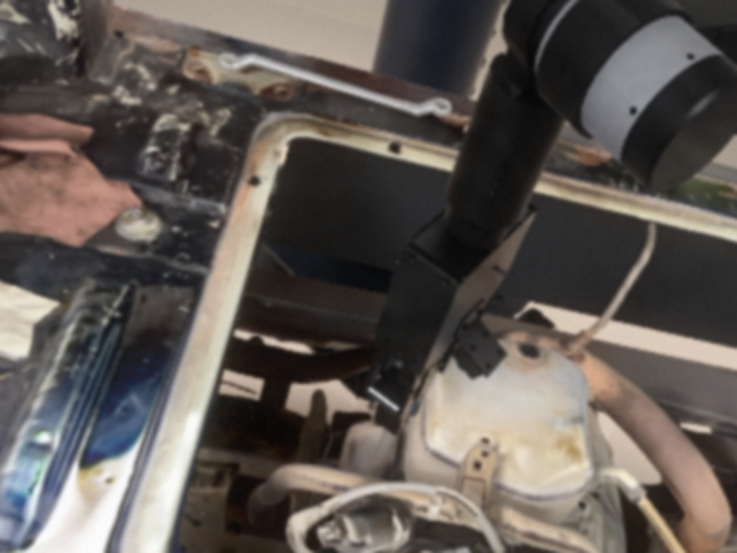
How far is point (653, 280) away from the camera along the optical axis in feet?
3.289

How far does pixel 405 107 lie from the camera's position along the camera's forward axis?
2.678ft

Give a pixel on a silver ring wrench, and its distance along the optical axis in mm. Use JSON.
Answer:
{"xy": [405, 107], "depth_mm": 816}

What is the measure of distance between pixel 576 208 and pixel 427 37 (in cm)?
34.3

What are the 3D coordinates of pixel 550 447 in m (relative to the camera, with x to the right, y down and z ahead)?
(0.152, 0.143, 0.654)

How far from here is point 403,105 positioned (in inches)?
32.14

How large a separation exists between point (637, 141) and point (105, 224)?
1.499 feet

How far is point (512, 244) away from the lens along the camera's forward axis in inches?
19.76

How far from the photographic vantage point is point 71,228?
646mm

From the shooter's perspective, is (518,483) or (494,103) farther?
(518,483)

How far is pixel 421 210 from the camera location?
38.04 inches

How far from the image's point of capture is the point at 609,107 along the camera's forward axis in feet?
1.083

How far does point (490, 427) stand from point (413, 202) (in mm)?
374

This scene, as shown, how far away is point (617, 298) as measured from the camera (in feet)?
2.825

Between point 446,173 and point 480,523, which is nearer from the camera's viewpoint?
point 480,523

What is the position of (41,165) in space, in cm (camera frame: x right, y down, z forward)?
(-25.6, -8.6, 67.3)

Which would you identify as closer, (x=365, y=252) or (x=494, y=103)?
(x=494, y=103)

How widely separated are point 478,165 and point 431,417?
29.1 cm
